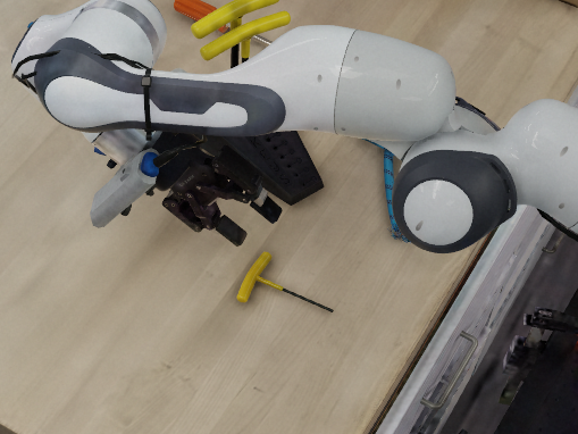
1. Say the depth of the large yellow hex key at pixel column 252, row 3. I need it in meters. No need to be exact.
Roughly 1.5 m
2. How far off is the medium yellow hex key at pixel column 248, row 31 from the small yellow hex key at pixel column 249, row 284? I need it in meters. No need to be exact.
Roughly 0.3 m
3. Work out how far the medium yellow hex key at pixel column 248, row 31 is from the camera's viewpoint. I need it in meters. No need to be exact.
Roughly 1.5 m
4. Estimate the distance from the camera to the spot at pixel column 564, row 414. I need it in meters. No need to be exact.
Roughly 1.6 m
5. Distance of the small yellow hex key at pixel column 249, row 284 from the lens? I need it in meters. No need to be exact.
Roughly 1.5 m
6. What's the range from the camera to the spot at pixel column 256, row 256? I need it in meters. No need to be exact.
Roughly 1.6 m
